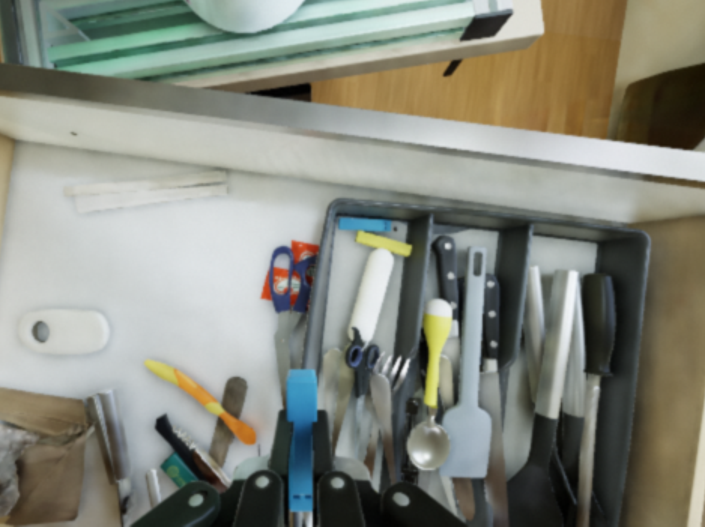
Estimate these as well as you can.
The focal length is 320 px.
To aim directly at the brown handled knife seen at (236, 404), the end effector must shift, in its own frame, down.
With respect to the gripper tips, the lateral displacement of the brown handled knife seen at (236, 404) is 8 cm left.
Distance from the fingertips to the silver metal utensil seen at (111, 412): 33 cm.
